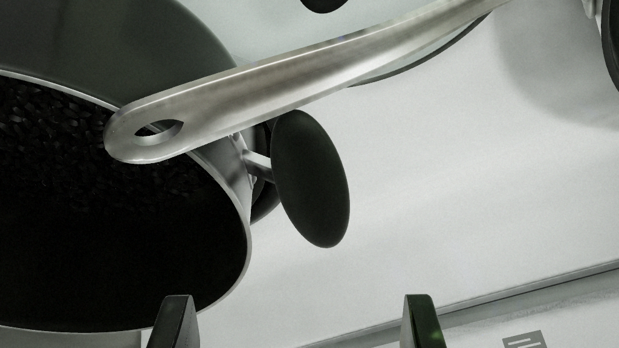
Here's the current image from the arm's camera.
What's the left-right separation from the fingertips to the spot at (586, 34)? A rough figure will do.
Looks like 18 centimetres to the right.
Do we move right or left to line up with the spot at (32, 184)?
Left, no doubt.
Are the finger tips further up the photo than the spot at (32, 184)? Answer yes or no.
No.
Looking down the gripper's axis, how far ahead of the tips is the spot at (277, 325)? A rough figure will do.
22 centimetres more.
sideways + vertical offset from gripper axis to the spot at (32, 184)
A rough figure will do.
The sideways and vertical offset from the gripper's axis to the spot at (32, 184) is 20 centimetres to the left and 8 centimetres down.
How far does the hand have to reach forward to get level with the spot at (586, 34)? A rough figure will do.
Roughly 22 centimetres.
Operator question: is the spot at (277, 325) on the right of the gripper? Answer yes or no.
no
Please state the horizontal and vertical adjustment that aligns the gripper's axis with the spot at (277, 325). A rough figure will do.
Move the gripper 3 centimetres to the left and 24 centimetres down.
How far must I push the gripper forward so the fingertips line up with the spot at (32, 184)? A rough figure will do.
Estimated 21 centimetres.
